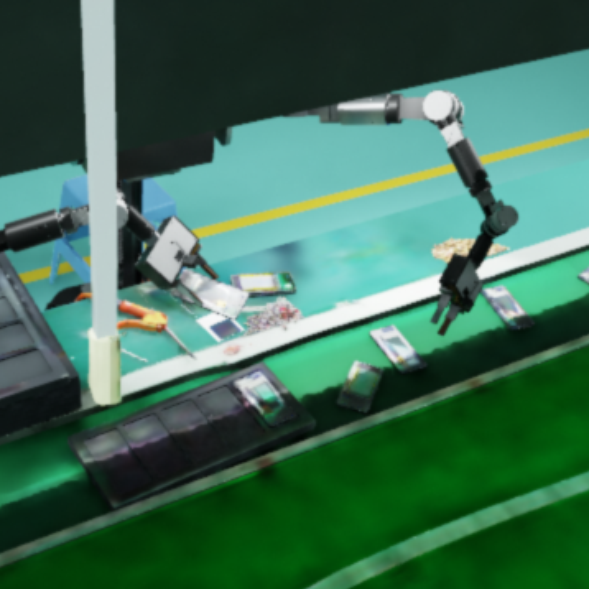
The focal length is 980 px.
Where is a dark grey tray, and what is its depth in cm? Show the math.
Position in the image: (155, 445)
Edges: (88, 475), (294, 395)
Apparent span = √((294 − 88)² + (475 − 395)²) = 221 px
Real span ≈ 52.5 cm
Depth = focal length × real span / apparent span = 980 × 52.5 / 221 = 232.8 cm
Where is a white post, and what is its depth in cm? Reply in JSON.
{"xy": [99, 134], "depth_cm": 176.1}
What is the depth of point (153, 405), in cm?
227.6
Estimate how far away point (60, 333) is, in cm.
242.2
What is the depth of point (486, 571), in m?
2.043
